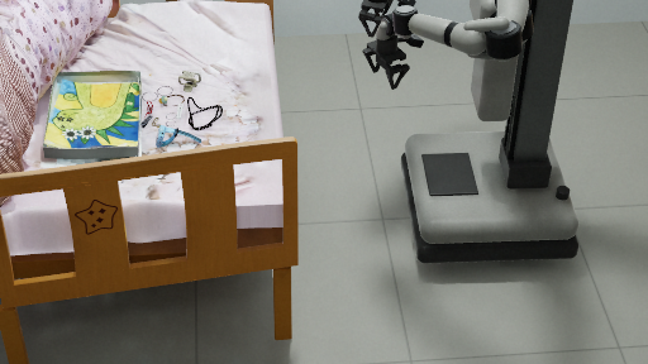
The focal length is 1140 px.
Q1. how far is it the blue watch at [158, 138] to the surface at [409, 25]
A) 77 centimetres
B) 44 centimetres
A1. A)

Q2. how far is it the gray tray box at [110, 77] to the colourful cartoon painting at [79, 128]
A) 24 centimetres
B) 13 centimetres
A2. A)

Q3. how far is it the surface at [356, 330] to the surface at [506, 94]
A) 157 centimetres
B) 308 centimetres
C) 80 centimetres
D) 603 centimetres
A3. C)

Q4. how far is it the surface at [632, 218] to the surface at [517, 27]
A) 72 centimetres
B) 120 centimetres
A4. B)

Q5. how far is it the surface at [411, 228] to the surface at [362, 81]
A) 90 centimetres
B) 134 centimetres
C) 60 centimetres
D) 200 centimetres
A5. A)

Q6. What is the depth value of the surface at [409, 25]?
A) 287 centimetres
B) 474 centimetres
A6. A)

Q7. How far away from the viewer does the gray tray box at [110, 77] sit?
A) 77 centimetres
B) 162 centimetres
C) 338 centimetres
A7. C)

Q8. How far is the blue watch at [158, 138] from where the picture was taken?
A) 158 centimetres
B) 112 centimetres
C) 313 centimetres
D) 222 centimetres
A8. C)

